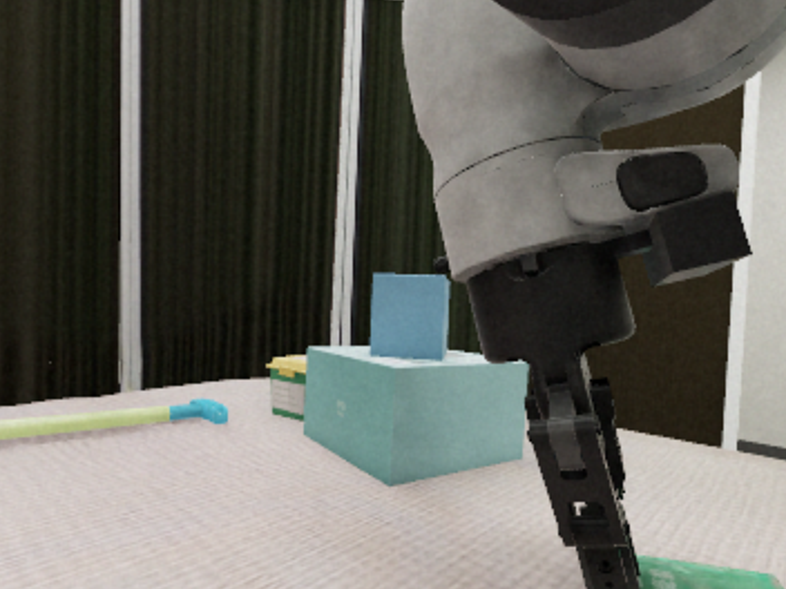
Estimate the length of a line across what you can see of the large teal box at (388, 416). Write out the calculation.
Real size ≈ 22.2 cm
Edges: (304, 412), (524, 423)
Apparent size = √((524 − 304)² + (423 − 412)²) = 220 px
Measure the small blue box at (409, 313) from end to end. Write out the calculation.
Real size ≈ 7.9 cm
Edges: (407, 358), (411, 274)
Apparent size = √((411 − 407)² + (358 − 274)²) = 84 px
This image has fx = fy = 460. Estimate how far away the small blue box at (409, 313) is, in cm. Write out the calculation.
Distance from the camera = focal length × real size ÷ apparent size = 460 × 7.9 ÷ 84 = 43.3 cm
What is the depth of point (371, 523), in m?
0.307
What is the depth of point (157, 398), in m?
0.654
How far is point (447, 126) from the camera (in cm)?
23.5
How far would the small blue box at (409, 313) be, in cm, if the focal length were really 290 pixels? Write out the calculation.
Distance from the camera = focal length × real size ÷ apparent size = 290 × 7.9 ÷ 84 = 27.3 cm
